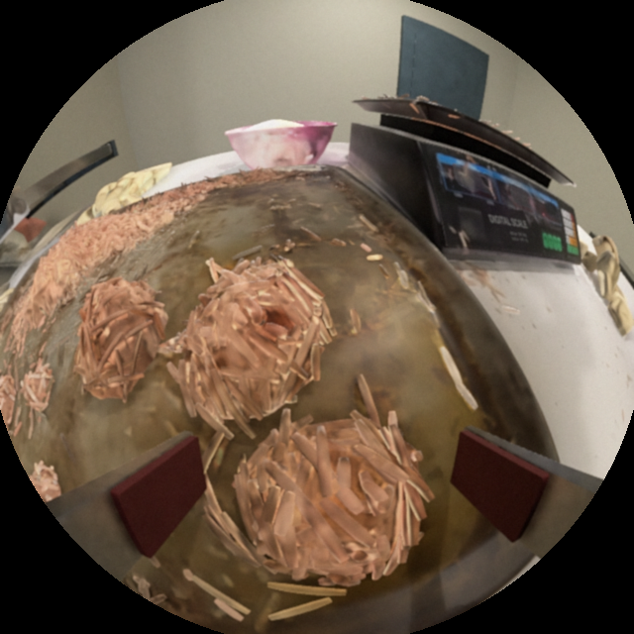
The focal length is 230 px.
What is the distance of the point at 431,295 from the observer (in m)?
0.13

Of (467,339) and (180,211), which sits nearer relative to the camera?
(467,339)

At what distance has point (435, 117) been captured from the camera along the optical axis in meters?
0.13

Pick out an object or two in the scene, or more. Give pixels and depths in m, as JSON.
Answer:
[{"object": "metal scale pan", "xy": [429, 111], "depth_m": 0.121}, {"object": "shredded filling ball", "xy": [366, 486], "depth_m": 0.046}, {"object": "black digital scale", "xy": [480, 176], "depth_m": 0.142}]

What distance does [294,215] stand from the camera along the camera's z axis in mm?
196

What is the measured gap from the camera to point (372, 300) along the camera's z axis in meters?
0.13

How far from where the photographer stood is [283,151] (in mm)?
255

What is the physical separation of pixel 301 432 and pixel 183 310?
0.334ft

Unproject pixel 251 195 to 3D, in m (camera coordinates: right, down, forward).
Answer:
(-0.077, -0.142, 0.233)

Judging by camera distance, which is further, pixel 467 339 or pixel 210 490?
pixel 467 339

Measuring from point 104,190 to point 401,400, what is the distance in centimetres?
64.6

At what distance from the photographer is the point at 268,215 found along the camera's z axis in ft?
0.65

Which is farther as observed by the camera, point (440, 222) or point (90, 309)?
point (440, 222)

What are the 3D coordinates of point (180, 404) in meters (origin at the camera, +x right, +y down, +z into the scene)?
(-0.064, 0.041, 0.089)

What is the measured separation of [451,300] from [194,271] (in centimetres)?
17.4

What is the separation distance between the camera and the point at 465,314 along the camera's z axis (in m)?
0.11

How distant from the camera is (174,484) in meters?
0.04

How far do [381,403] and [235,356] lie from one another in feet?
0.21
